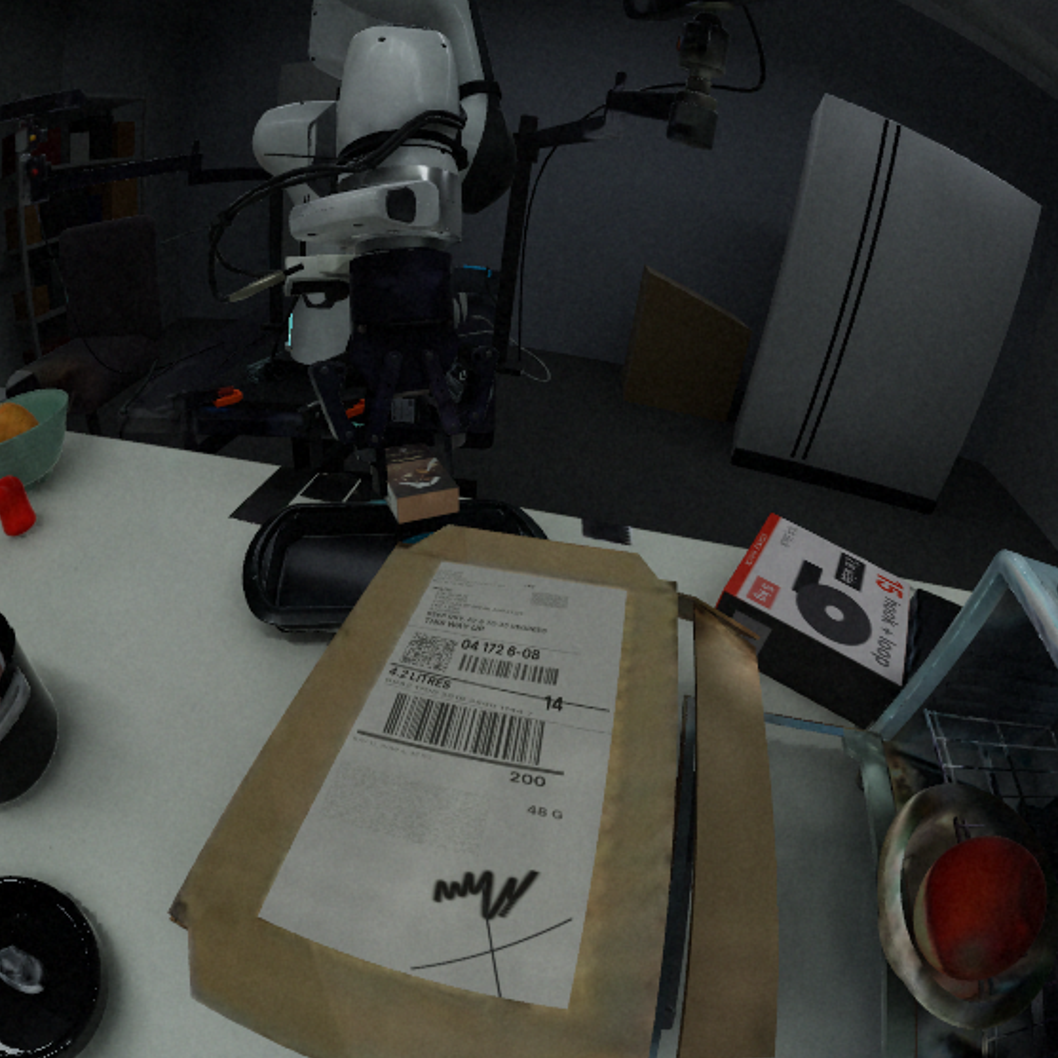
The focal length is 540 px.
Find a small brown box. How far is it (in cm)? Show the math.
Location: (420, 475)
Endpoints: (387, 486), (448, 474)
Size in pixels = √((448 − 387)² + (486 − 474)²) = 62 px
Physical size ≈ 4.6 cm
Depth = focal length × physical size ÷ size in pixels = 540 × 4.6 ÷ 62 = 40.1 cm
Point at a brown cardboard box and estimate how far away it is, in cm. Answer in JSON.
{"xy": [451, 840], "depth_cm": 16.1}
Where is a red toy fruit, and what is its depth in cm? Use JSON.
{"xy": [986, 910], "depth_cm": 13.5}
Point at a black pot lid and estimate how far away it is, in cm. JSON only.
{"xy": [86, 939], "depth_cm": 14.8}
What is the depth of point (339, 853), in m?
0.152
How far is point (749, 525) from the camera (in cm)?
208.7
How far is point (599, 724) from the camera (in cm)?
20.7
